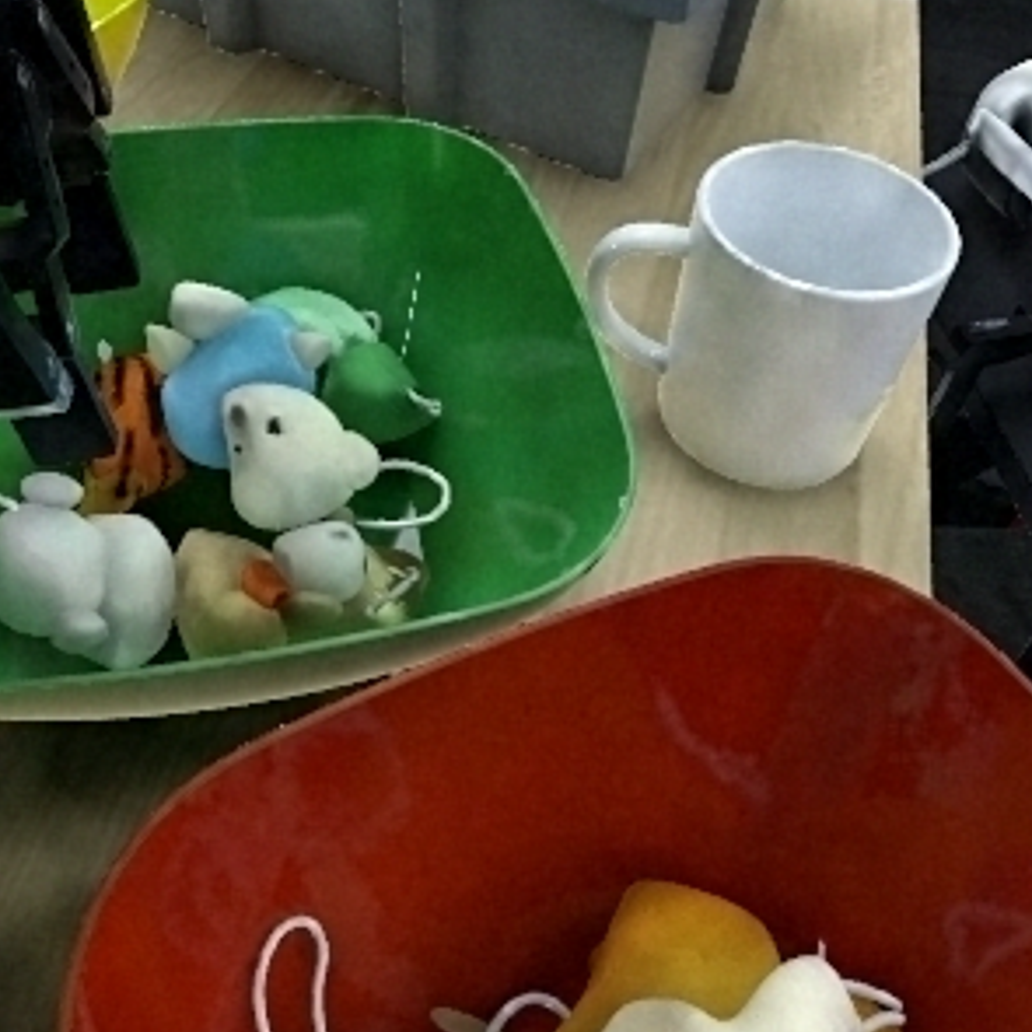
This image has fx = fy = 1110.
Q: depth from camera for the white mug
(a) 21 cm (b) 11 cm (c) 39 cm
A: c
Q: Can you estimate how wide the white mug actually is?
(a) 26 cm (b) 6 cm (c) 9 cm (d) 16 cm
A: c
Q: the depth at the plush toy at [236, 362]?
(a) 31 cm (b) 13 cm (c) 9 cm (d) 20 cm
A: a
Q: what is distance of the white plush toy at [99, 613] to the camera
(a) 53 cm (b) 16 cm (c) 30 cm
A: c
